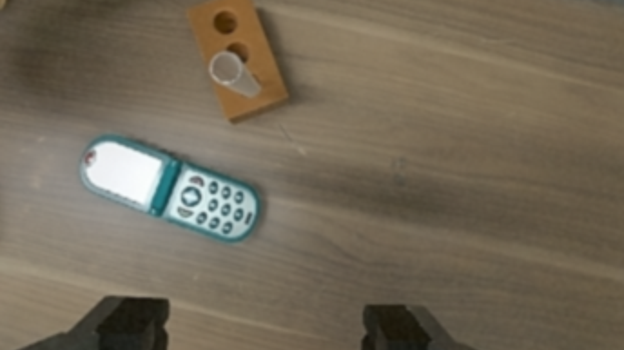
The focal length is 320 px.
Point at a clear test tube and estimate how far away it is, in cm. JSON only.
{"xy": [242, 71], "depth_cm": 14.9}
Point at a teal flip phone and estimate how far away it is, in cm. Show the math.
Location: (216, 196)
Edge pixels: (81, 155), (257, 220)
Apparent span = √((257 − 81)² + (220 − 155)²) = 188 px
Real span ≈ 15.9 cm
Depth = focal length × real span / apparent span = 320 × 15.9 / 188 = 27.1 cm
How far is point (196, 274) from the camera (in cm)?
28.4
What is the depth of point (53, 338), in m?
0.060
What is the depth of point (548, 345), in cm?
28.8
